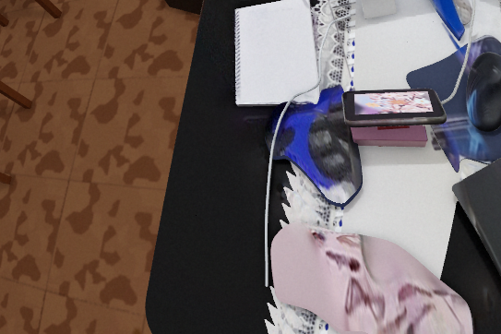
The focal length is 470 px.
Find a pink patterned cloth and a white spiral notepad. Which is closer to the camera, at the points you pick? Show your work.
Pink patterned cloth: pixel (339, 273), depth ≈ 63.9 cm
White spiral notepad: pixel (269, 59), depth ≈ 80.1 cm
Depths: 63.9 < 80.1
Closer: pink patterned cloth
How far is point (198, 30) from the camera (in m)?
0.885
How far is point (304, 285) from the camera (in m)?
0.651
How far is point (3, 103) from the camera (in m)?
2.102
